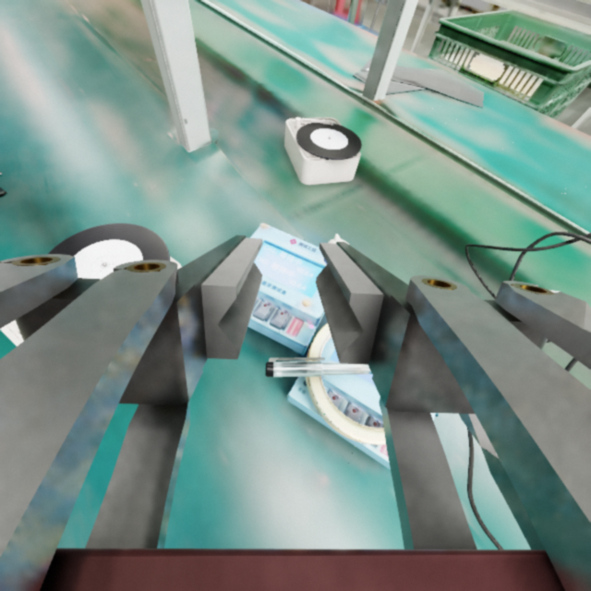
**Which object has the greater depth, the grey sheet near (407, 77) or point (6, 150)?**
The grey sheet near (407, 77).

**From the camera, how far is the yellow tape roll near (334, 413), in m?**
0.167 metres.

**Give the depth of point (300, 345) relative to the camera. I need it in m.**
0.223 metres.

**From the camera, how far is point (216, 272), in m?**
0.062 metres.

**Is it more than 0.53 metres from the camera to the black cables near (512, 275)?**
No.

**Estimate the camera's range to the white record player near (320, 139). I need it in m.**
0.392 metres.

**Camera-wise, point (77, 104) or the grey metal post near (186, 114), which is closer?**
The grey metal post near (186, 114).

